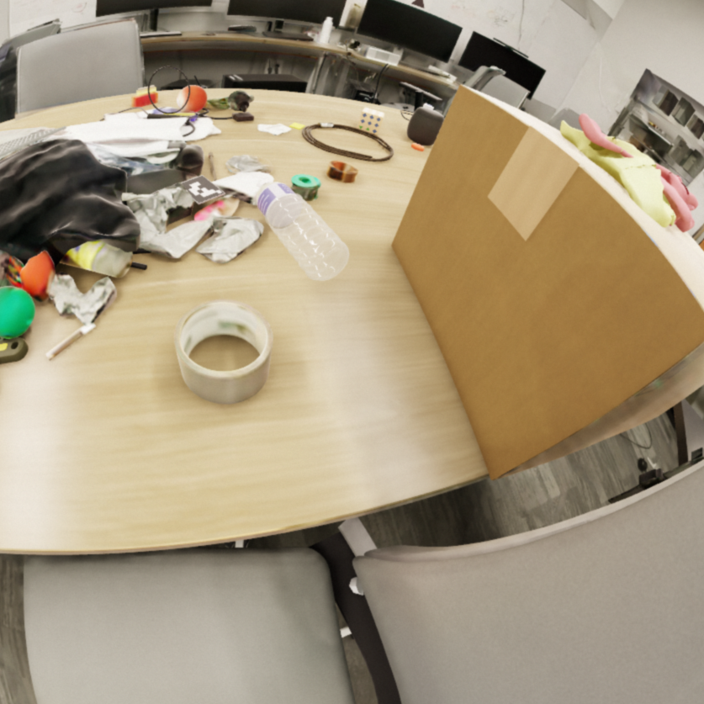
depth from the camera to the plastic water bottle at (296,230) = 40 cm
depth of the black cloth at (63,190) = 32 cm
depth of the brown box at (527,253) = 27 cm
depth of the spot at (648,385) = 18 cm
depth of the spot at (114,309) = 33 cm
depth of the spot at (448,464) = 33 cm
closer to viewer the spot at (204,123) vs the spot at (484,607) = The spot at (484,607)
